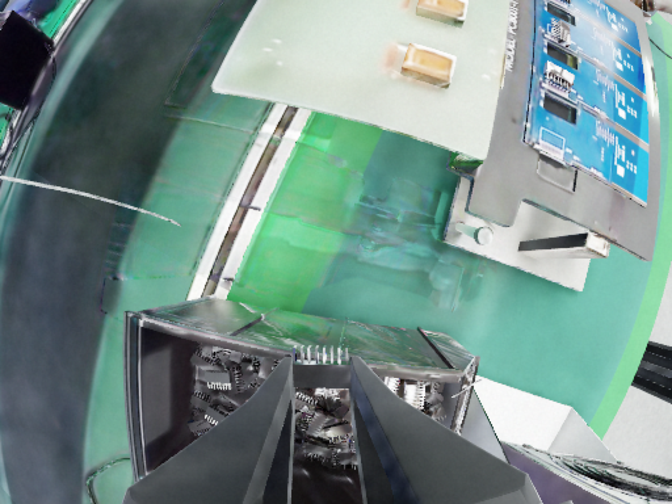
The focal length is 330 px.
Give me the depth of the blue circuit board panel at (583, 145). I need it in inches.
6.1

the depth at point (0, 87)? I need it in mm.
263

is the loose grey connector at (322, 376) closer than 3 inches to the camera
Nope

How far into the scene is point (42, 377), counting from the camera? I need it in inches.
12.5

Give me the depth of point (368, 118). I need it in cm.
14.4

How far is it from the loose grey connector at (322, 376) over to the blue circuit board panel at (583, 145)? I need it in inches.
7.7

